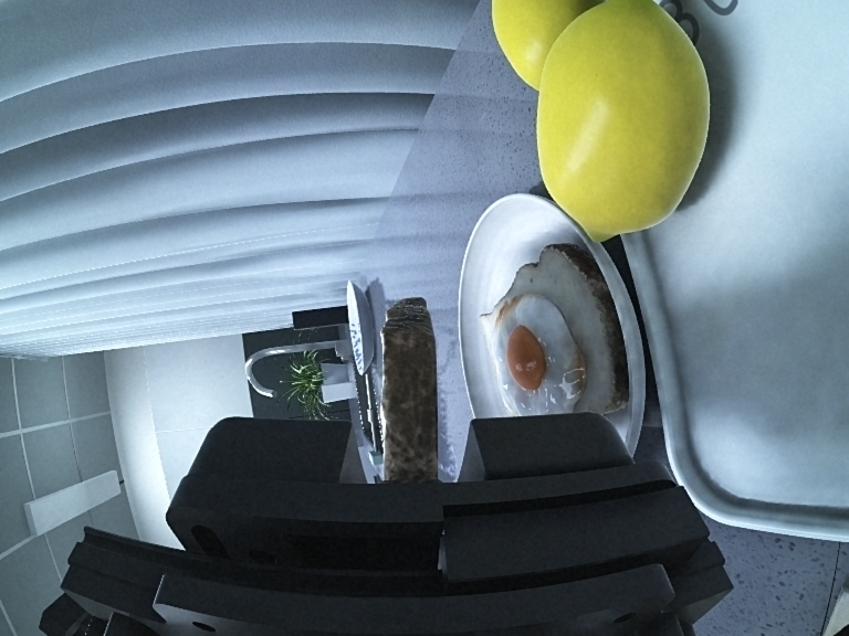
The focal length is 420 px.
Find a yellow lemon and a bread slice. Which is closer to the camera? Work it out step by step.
Yellow lemon: pixel (607, 86), depth: about 9.7 cm
Bread slice: pixel (404, 455), depth: about 12.6 cm
Depths: 9.7 < 12.6
Answer: yellow lemon
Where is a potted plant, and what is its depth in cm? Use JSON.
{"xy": [326, 373], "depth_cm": 197.1}
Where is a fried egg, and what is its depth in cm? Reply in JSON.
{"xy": [527, 322], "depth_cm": 22.1}
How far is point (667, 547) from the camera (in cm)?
3.3
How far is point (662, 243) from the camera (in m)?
0.151
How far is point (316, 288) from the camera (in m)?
1.288
